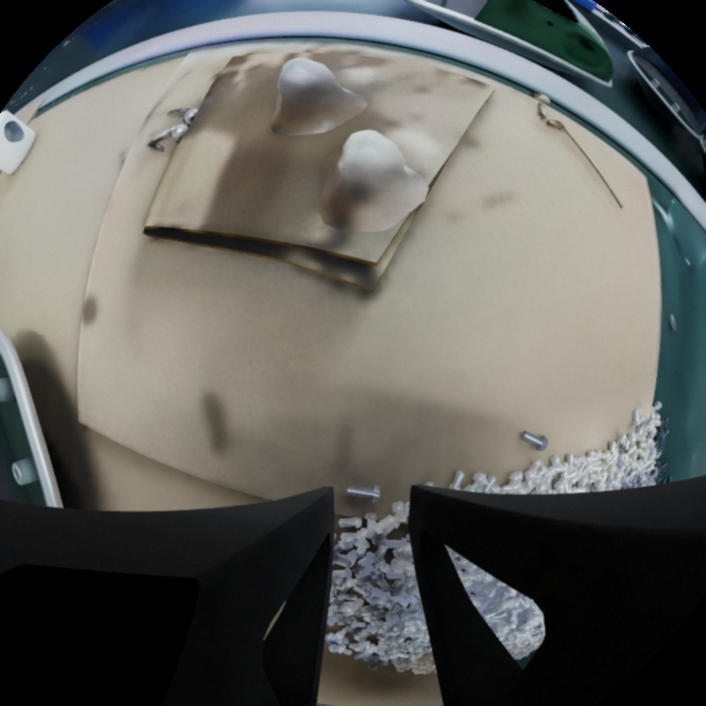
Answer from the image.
> Along the viewing direction, how far away is the point at x=297, y=197? No need to be exact.
8 centimeters
> how far is it the point at x=400, y=300 to the small brown board located at x=323, y=187
No need to be exact.
4 centimeters
> Report the depth value at the small brown board located at x=323, y=187. No need to be exact.
8 centimeters
